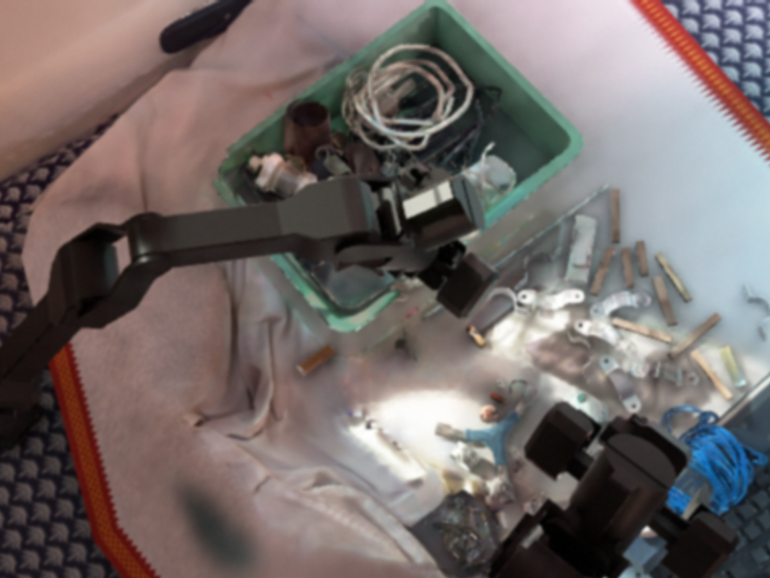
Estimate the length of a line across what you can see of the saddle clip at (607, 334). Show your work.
Real span ≈ 7.5 cm
Edge pixels: (576, 320), (635, 348)
Apparent span = sqrt((635 - 576)^2 + (348 - 320)^2) = 65 px
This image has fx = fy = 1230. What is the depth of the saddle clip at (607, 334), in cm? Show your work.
Distance from the camera = focal length * real span / apparent span = 1230 * 7.5 / 65 = 141.9 cm
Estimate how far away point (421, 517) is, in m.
1.395
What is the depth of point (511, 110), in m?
1.563
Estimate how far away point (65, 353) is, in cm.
150.3
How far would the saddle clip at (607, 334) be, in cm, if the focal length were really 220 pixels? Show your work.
Distance from the camera = focal length * real span / apparent span = 220 * 7.5 / 65 = 25.4 cm
